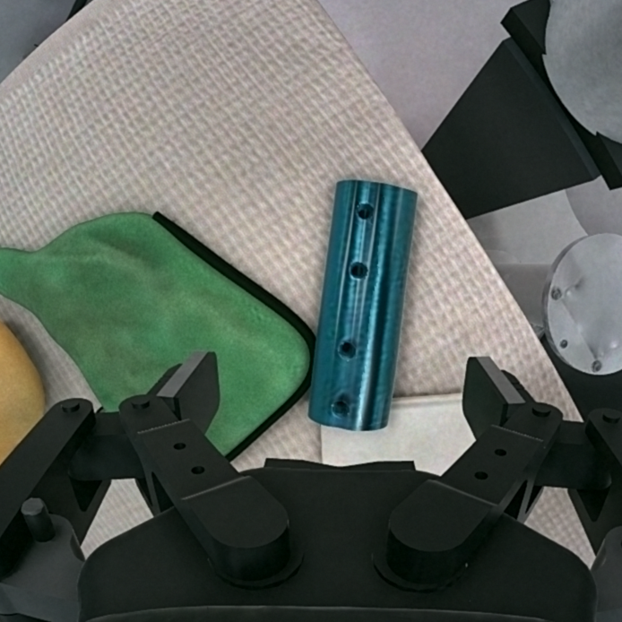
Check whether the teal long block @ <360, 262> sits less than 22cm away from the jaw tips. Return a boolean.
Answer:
True
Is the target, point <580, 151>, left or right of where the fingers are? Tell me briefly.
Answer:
Right, as far as I can tell.
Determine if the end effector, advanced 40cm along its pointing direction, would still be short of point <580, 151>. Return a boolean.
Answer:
False
